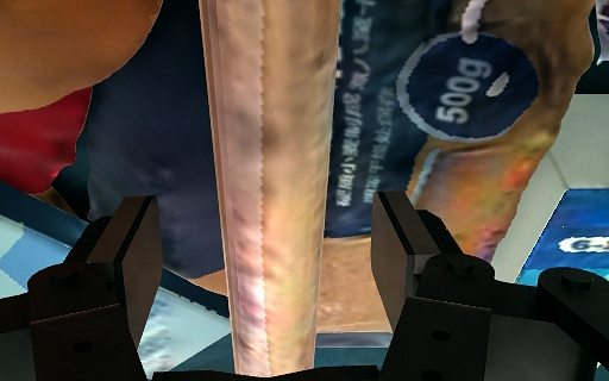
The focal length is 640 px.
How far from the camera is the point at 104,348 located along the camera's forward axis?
8.2 centimetres

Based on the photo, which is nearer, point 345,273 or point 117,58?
point 117,58

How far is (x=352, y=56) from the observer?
0.141 metres

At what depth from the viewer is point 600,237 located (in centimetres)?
16.9

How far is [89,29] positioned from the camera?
0.381ft

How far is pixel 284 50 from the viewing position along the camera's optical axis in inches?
4.25

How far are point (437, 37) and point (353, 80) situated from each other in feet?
0.067

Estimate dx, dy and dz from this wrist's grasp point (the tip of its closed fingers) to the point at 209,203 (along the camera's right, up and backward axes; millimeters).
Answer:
(-16, 8, -19)

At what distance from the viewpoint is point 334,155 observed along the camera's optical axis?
0.162 metres

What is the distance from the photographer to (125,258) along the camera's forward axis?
120 mm

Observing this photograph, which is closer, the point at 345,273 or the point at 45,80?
the point at 45,80

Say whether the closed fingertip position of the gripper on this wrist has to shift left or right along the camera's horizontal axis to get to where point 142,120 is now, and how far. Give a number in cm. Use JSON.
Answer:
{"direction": "left", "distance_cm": 3.0}

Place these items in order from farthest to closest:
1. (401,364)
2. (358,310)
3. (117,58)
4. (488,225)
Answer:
1. (358,310)
2. (488,225)
3. (117,58)
4. (401,364)

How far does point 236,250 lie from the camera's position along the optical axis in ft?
0.493

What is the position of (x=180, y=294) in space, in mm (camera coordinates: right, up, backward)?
(-41, -34, -210)

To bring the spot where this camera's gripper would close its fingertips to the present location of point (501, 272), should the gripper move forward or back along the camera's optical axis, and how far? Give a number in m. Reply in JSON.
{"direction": "forward", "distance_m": 0.037}

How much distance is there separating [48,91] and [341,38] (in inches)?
2.60

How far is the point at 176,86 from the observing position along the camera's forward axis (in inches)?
5.66

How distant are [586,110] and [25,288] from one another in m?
0.176

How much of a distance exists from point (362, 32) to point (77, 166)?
0.103m

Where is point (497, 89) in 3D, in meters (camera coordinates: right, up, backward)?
(0.045, 0.023, -0.150)

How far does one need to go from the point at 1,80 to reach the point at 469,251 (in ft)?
0.441

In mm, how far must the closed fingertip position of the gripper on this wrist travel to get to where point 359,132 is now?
34

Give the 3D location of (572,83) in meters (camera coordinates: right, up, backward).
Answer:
(0.063, 0.025, -0.150)

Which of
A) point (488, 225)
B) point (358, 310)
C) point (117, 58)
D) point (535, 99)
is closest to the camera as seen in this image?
point (117, 58)

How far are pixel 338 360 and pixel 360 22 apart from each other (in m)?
0.188

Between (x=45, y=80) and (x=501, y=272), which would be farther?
(x=501, y=272)
